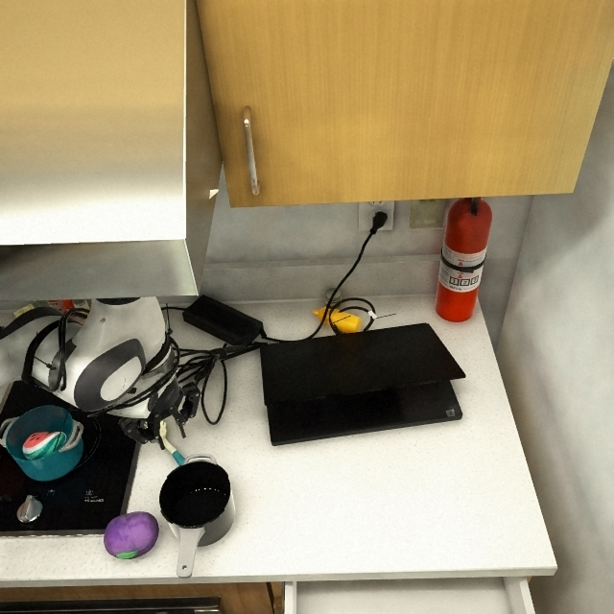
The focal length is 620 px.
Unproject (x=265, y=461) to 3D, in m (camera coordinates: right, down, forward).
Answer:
(-0.075, 0.277, 1.110)

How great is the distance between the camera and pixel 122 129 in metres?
0.574

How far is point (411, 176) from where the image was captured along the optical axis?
0.784m

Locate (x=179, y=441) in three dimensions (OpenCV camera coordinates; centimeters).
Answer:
(-23.5, 24.9, 114.9)

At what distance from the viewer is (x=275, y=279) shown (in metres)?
1.357

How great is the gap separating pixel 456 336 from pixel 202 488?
0.598m

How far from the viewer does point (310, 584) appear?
3.644ft

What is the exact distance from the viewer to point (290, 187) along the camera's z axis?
79.6 centimetres

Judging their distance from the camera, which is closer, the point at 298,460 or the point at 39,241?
the point at 39,241

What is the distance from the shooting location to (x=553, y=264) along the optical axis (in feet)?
3.634

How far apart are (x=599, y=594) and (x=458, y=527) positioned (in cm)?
23.7

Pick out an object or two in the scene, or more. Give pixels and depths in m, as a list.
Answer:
- purple eggplant plush (119, 539): 0.959 m
- black pot (212, 515): 1.040 m
- yellow mustard bottle (356, 322): 1.289 m
- laptop power adapter (219, 314): 1.343 m
- fire extinguisher (453, 271): 1.233 m
- black laptop (406, 385): 1.083 m

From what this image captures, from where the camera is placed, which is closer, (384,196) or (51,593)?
(384,196)

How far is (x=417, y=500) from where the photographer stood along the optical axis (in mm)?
1044

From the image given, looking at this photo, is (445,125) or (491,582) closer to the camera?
(445,125)

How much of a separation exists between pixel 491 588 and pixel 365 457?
31.7 cm

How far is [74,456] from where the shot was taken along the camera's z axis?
43.05 inches

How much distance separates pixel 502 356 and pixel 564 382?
1.207 ft
